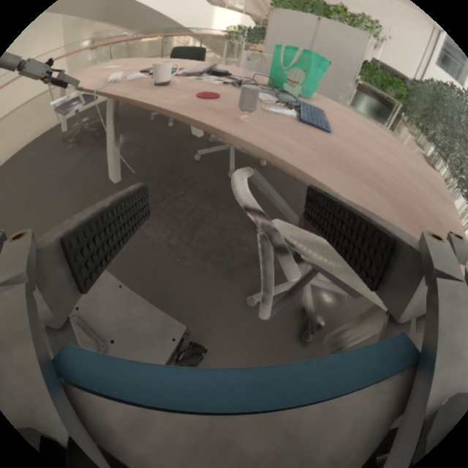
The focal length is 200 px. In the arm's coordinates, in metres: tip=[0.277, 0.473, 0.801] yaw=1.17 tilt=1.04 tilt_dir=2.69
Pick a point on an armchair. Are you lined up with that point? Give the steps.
Armchair: pixel (297, 278)
Where the gripper would land if lowered vertically: (208, 335)
Gap right in the picture ≈ 0.147 m
Gap up in the picture ≈ 0.028 m
Picture right, in the arm's axes = (cos(yaw), sin(yaw)) = (cos(1.17), sin(1.17)) = (0.390, 0.921)
Picture up, in the arm's axes = (-sin(yaw), cos(yaw)) = (-0.921, 0.390)
Move = gap right × picture right + gap up × picture up = 0.147 × (0.390, 0.921) + 0.028 × (-0.921, 0.390) = (0.032, 0.146) m
New position = tip + move = (0.277, 0.473) + (0.032, 0.146) = (0.309, 0.619) m
Distance to move = √(0.032² + 0.146²) = 0.149 m
Lined up (within 0.02 m)? 0.149 ≥ 0.02, so no
